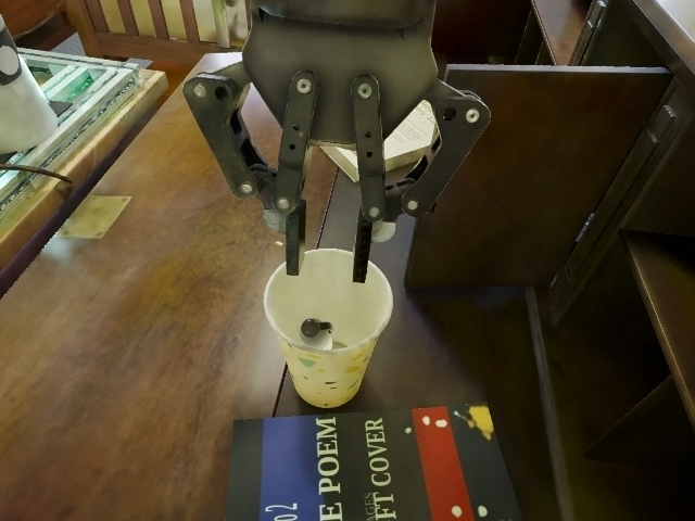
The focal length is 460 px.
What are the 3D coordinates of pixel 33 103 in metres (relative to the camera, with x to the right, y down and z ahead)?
(-0.438, -0.219, 0.636)

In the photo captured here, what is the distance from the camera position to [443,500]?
0.303 metres

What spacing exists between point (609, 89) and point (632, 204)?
83 millimetres

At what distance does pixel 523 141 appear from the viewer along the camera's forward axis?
13.25 inches

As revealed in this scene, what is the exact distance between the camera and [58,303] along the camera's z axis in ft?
1.567

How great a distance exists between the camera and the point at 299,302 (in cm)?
36.4

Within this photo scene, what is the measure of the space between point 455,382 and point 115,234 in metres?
0.424

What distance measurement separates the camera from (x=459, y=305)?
0.452m

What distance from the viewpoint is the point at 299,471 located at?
0.311 metres

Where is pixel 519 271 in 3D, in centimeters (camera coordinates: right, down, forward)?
(16.9, 1.1, 44.7)

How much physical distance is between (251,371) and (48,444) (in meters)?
0.169

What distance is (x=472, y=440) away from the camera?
33.2 centimetres

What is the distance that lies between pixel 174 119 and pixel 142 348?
44.4 cm

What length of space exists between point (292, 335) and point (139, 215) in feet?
1.020

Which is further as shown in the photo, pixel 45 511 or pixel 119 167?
pixel 119 167

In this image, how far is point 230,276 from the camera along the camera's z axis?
48.1 centimetres

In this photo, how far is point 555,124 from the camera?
1.073ft

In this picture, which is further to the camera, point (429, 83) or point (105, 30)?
point (105, 30)

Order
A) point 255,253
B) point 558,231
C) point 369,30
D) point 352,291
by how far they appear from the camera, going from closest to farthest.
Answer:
point 369,30 → point 352,291 → point 558,231 → point 255,253

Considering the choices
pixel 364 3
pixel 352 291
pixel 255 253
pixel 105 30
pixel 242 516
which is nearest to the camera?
pixel 364 3

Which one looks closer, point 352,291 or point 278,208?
point 278,208

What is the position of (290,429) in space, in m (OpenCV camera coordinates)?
(-0.041, 0.123, 0.331)

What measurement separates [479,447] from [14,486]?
352mm
